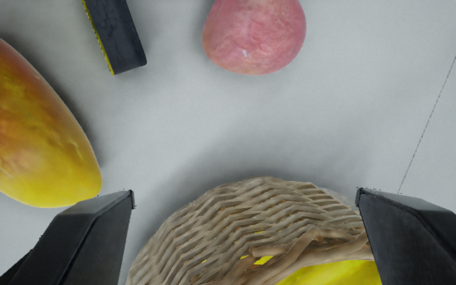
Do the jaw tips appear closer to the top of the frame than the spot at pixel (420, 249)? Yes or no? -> Yes.
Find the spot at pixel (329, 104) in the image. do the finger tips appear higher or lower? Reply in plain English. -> The finger tips are lower in the image.
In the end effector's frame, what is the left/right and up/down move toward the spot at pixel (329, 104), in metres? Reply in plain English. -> The sideways and vertical offset from the gripper's axis to the spot at pixel (329, 104) is 0.077 metres to the right and 0.032 metres down.
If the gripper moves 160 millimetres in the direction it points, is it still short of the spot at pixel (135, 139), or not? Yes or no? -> No
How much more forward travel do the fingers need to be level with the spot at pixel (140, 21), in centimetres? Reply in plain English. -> Measured along the approach axis, the fingertips are short of the spot at pixel (140, 21) by 14.4 centimetres.
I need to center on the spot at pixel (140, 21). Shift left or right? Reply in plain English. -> To line up with the spot at pixel (140, 21), the gripper must shift left.
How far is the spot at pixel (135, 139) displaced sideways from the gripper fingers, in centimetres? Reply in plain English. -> The lateral move that lines the hand up with the spot at pixel (135, 139) is 6.0 centimetres to the left.
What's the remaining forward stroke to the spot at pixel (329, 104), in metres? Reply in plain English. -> The remaining forward travel before the fingers are even with the spot at pixel (329, 104) is 0.172 metres.
